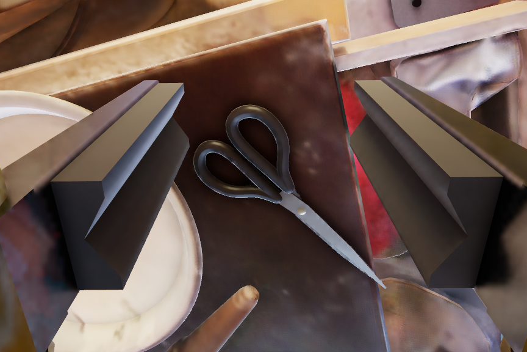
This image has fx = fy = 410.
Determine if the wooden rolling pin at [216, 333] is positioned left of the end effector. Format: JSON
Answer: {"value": true}
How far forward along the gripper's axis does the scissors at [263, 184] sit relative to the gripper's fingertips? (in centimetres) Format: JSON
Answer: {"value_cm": 14.3}
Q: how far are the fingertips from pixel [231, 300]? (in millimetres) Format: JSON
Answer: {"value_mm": 235}
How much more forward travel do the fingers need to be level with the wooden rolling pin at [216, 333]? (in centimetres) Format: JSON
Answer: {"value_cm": 12.3}
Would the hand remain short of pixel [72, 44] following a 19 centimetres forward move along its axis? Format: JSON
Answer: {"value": true}
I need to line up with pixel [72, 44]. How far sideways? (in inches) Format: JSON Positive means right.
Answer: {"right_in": -8.9}
